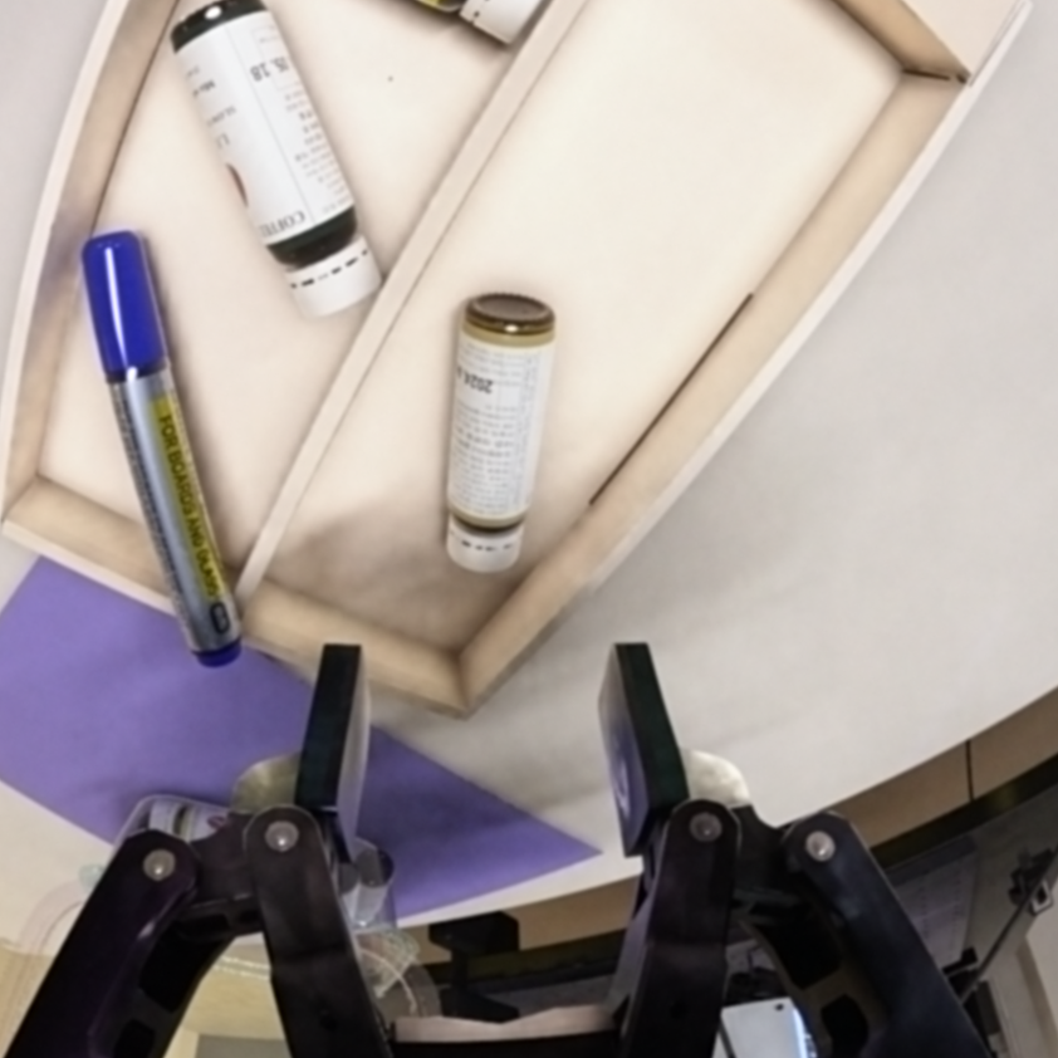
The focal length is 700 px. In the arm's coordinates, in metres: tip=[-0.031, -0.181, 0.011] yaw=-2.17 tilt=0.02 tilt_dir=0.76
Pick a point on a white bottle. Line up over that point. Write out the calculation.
White bottle: at (489, 380)
Going straight down, the gripper lands at: (482, 500)
Offset right in the image ≈ 0.000 m
Offset up in the image ≈ 0.035 m
Image right, in the arm's axes = (cos(yaw), sin(yaw)) = (cos(-2.17), sin(-2.17)) = (-0.564, -0.826)
Image up, in the arm's axes = (-sin(yaw), cos(yaw)) = (0.826, -0.564)
Move = offset right × image right + offset up × image up = 0.000 × (-0.564, -0.826) + 0.035 × (0.826, -0.564) = (0.029, -0.020) m
New position = tip + move = (-0.031, -0.181) + (0.029, -0.020) = (-0.002, -0.201) m
Distance to move = √(0.029² + (-0.020)²) = 0.035 m
Lined up to begin with (within 0.02 m)? 0.035 ≥ 0.02, so no
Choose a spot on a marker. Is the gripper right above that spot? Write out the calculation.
Marker: at (194, 544)
Going straight down, the gripper lands at: (482, 500)
Offset right in the image ≈ -0.080 m
Offset up in the image ≈ -0.010 m
Image right, in the arm's axes = (cos(yaw), sin(yaw)) = (cos(-2.17), sin(-2.17)) = (-0.564, -0.826)
Image up, in the arm's axes = (-sin(yaw), cos(yaw)) = (0.826, -0.564)
Move = offset right × image right + offset up × image up = -0.080 × (-0.564, -0.826) + (-0.010) × (0.826, -0.564) = (0.037, 0.072) m
New position = tip + move = (-0.031, -0.181) + (0.037, 0.072) = (0.006, -0.109) m
Distance to move = √(0.037² + 0.072²) = 0.081 m
Lined up (within 0.02 m)? 0.081 ≥ 0.02, so no
